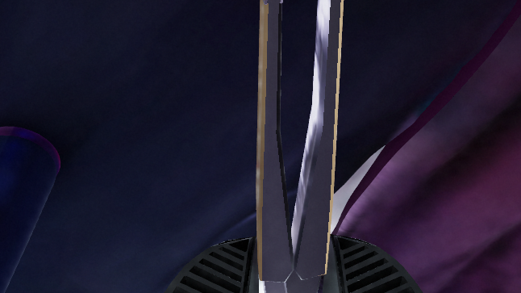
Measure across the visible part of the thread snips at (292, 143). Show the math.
Real span ≈ 1.4 cm
Endpoints: (257, 142), (336, 145)
Apparent span = √((336 - 257)² + (145 - 142)²) = 79 px
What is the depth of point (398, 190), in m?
0.287
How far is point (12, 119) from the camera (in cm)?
24.2
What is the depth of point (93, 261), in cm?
30.1
